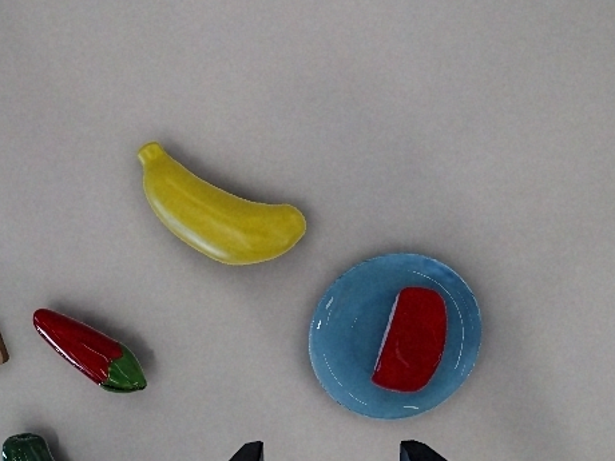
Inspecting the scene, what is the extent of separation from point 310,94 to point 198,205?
0.278 feet

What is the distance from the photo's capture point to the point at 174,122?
223 millimetres

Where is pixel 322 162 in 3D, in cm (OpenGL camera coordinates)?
(0.8, 3.6, -22.2)

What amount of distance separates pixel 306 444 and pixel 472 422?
100mm

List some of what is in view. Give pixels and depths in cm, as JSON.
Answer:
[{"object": "red chili pepper", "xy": [104, 354], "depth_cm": 20.5}, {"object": "yellow banana", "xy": [243, 223], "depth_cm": 19.3}]

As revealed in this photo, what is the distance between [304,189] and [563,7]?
0.675 ft

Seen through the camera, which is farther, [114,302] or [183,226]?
[114,302]

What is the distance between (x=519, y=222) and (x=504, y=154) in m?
0.040

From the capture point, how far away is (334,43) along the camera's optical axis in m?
0.219

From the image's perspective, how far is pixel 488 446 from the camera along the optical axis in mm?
229

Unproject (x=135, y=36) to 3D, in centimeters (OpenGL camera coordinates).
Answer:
(-10.3, 11.3, -22.1)

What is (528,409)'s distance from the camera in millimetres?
227

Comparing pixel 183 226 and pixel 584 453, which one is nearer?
pixel 183 226

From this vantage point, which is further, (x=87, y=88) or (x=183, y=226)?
(x=87, y=88)

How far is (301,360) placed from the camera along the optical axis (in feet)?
0.747

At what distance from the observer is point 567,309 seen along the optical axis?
223 millimetres

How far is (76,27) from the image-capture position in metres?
0.221

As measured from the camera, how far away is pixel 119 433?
0.765 ft
